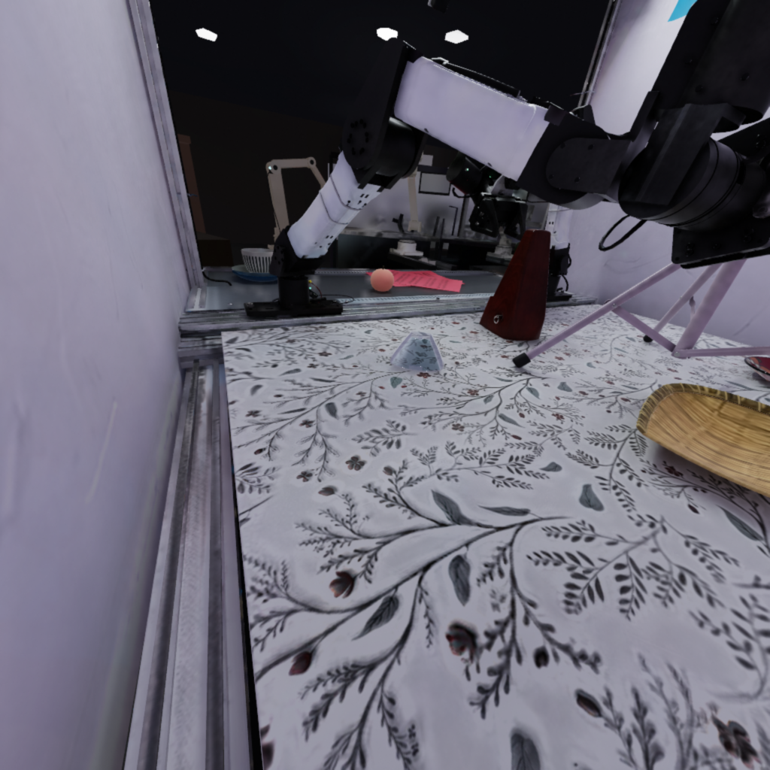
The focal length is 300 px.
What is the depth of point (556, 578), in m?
0.201
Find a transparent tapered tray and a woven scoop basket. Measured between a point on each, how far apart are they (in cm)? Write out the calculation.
Transparent tapered tray: at (413, 352), depth: about 50.9 cm
Woven scoop basket: at (740, 428), depth: about 36.4 cm
Gap in the image plane: about 39.2 cm
Depth gap = 50.9 - 36.4 = 14.5 cm
Distance = sqrt(gap in the image plane^2 + depth gap^2) = sqrt(39.2^2 + 14.5^2) = 41.8 cm
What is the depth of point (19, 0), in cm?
19.7
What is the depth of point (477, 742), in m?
0.135
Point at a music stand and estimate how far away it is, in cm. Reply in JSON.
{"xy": [718, 283], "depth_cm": 41.4}
